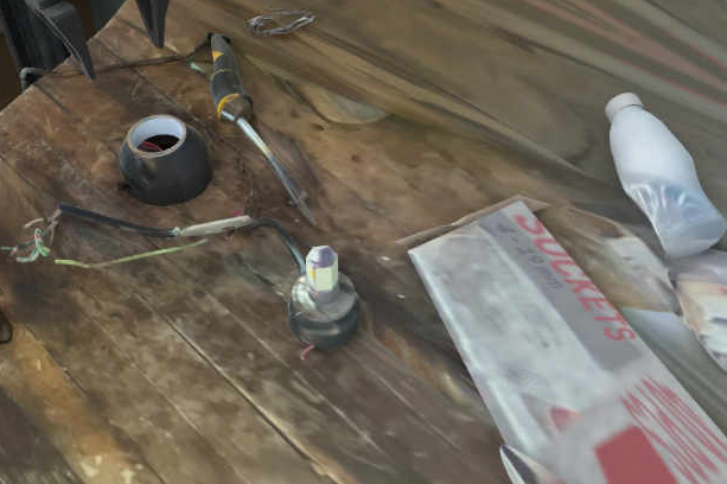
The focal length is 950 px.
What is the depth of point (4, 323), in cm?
76.0
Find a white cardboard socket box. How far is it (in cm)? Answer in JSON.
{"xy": [528, 303], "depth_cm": 71.9}
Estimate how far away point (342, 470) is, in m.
0.663
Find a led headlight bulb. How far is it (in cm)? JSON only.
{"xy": [320, 281], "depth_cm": 69.2}
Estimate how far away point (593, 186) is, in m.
0.813
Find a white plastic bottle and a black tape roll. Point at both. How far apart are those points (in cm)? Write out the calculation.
White plastic bottle: pixel (695, 228), depth ≈ 72.0 cm
Black tape roll: pixel (182, 176), depth ≈ 81.7 cm
Gap across the image ≈ 40.2 cm
Depth gap = 81.7 - 72.0 = 9.7 cm
Distance = √(gap across the image² + depth gap²) = √(40.2² + 9.7²) = 41.4 cm
